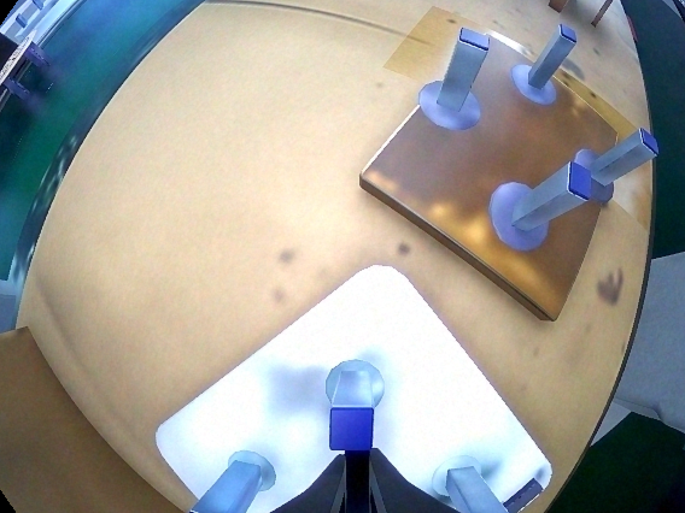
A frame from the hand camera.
[request] distance camera the brown jig plate seen at [464, 146]
(in centimetres) Reply in plain English.
[reply] About 12 centimetres.
[request] When you look at this picture and think about how far things are from the camera, which would you say is nearer, pixel [305, 320] or pixel [356, 411]? Reply in plain English.
[reply] Pixel [356, 411] is nearer the lens.
[request] Could you tell me how far apart pixel [433, 488] and pixel [656, 246] really are (centimetres)? Reply in plain English.
[reply] Looks like 166 centimetres.
[request] Which one is closer up, pixel [171, 425] or pixel [656, 246]? Reply in plain English.
[reply] Should be pixel [171, 425].
[request] Where along the depth axis is pixel [355, 367], counting from the camera (centimetres)? Reply in plain English.
[reply] 10 centimetres from the camera.
